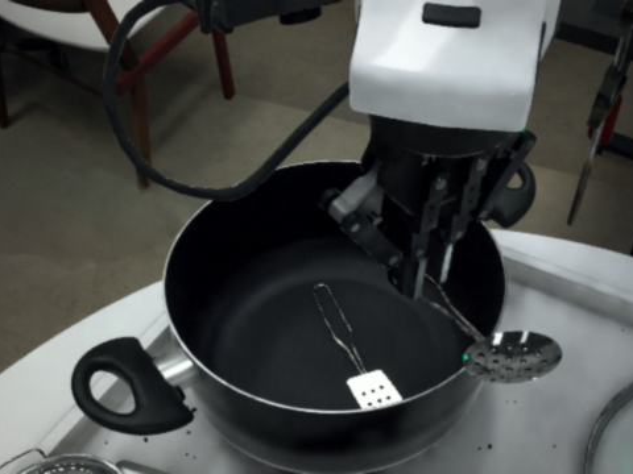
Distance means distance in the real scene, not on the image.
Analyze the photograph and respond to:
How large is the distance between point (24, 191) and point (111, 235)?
0.943 ft

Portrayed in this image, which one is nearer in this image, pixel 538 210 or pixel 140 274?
pixel 140 274

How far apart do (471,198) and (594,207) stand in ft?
4.952

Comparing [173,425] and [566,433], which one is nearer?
[173,425]

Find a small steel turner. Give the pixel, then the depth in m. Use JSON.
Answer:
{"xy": [364, 381], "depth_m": 0.570}

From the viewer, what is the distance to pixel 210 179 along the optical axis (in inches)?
73.12

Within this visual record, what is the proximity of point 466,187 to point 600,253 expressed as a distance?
36.3cm

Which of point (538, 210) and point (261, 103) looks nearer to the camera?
point (538, 210)

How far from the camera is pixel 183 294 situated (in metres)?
0.574

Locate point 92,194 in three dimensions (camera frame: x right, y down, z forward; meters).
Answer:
(-0.547, -0.105, 1.822)

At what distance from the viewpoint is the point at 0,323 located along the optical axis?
5.041 feet

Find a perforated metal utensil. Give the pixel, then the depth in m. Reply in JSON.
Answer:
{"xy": [549, 346], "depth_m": 0.390}

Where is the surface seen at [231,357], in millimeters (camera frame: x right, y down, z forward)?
(-69, 98, 595)

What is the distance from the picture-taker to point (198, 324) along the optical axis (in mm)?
601

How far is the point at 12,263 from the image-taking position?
1.657m

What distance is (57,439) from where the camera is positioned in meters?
0.521

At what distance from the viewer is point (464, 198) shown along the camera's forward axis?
0.381 meters

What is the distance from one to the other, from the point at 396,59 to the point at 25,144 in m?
1.905

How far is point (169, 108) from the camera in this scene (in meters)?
2.081
